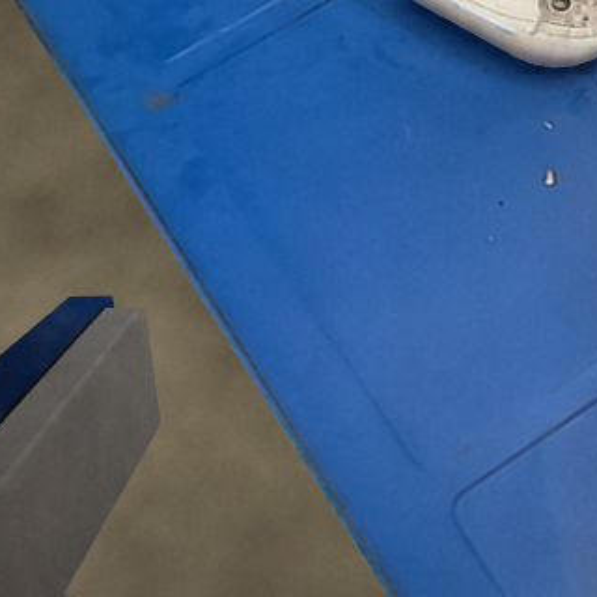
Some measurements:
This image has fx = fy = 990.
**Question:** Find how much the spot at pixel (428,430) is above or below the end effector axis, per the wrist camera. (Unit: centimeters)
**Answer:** down by 6.5 centimeters

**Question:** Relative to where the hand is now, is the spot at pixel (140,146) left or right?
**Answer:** left

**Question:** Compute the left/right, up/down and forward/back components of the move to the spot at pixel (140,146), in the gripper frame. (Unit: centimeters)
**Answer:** left by 7.0 centimeters, down by 1.2 centimeters and forward by 15.2 centimeters

